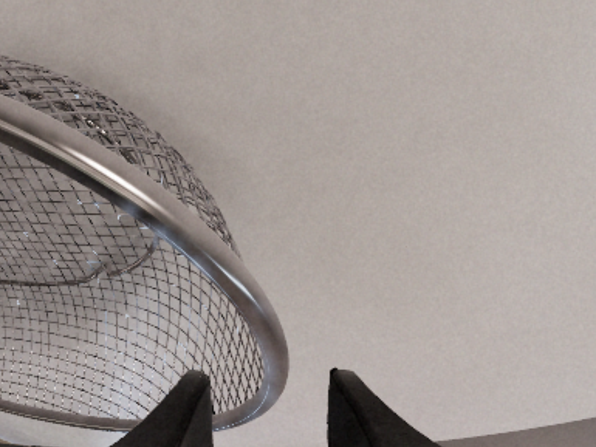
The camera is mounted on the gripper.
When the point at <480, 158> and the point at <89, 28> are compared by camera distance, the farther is the point at <480, 158>.
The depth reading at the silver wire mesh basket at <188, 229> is 74 mm.
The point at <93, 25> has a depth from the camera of 114 mm.
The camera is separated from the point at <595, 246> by 163 mm.
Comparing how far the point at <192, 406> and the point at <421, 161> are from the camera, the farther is the point at <421, 161>.
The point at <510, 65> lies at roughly 114 mm from the camera.
